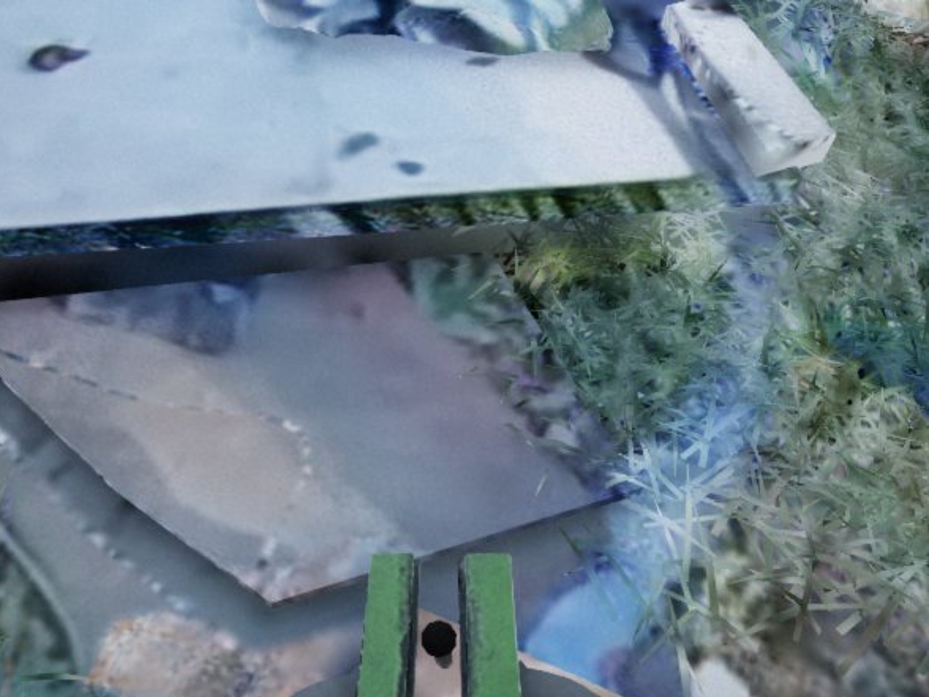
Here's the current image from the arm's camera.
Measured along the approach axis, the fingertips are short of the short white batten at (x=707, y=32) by 22.4 cm.
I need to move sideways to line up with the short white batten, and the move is 9.6 cm right.
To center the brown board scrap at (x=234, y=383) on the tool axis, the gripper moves 6.8 cm left and 2.1 cm down.
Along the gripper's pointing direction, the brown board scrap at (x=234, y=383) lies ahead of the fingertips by 14.5 cm.
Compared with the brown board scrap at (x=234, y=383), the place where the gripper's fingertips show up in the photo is lower.
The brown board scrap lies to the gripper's left.
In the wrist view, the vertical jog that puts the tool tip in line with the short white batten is 8.4 cm up.
